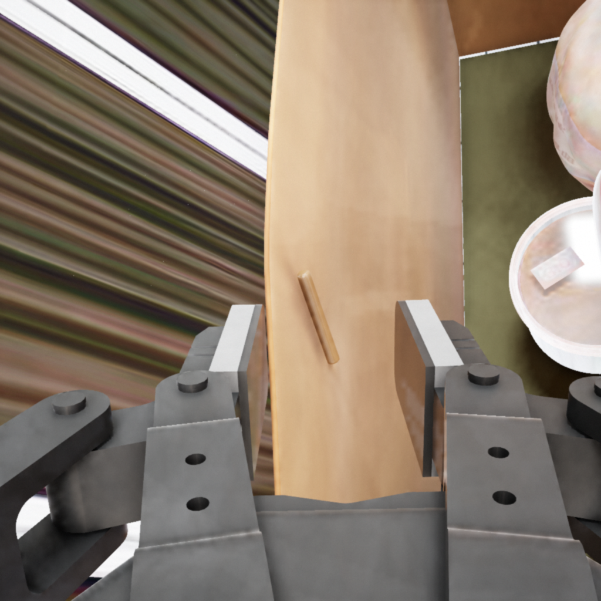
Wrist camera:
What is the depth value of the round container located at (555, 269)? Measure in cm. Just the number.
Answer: 36.2
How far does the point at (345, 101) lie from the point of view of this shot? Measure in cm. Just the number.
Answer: 22.7
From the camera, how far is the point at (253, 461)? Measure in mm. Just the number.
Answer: 129
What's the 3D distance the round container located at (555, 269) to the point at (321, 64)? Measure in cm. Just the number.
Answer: 20.7
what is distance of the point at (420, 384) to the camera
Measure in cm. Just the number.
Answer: 12.6
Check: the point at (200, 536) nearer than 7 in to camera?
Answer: yes
